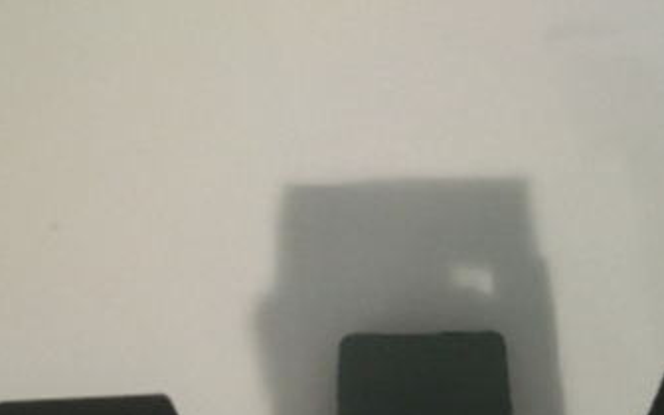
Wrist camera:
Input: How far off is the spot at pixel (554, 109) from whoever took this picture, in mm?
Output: Approximately 188 millimetres.
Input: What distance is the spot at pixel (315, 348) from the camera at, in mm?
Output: I'd estimate 175 millimetres.
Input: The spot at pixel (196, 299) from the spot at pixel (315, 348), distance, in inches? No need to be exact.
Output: About 2 inches.
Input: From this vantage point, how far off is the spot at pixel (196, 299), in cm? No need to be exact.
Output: Roughly 19 centimetres.
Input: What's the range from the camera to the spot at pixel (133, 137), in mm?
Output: It's about 219 millimetres away.
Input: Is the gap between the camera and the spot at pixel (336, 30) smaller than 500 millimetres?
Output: yep
